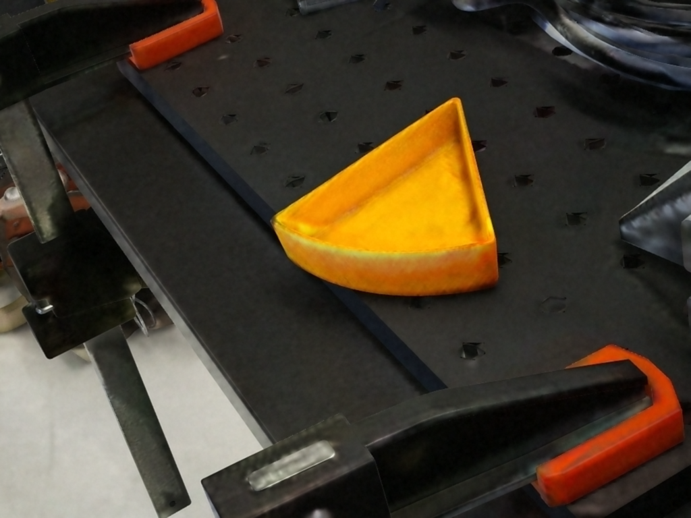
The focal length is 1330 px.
quick check: the orange wedge tray at <401, 234> or point <681, 467> closer to cam? Tell me briefly.
Answer: Point <681, 467>, by the look of it.
Distance of point <510, 383> from the lens? Roughly is fine. Tell me briefly.
Answer: About 29cm from the camera.
In the actual world, point <376, 215> is how far from point <102, 365>? Roughly is fine. Tell me briefly.
Answer: It comes to 22cm.
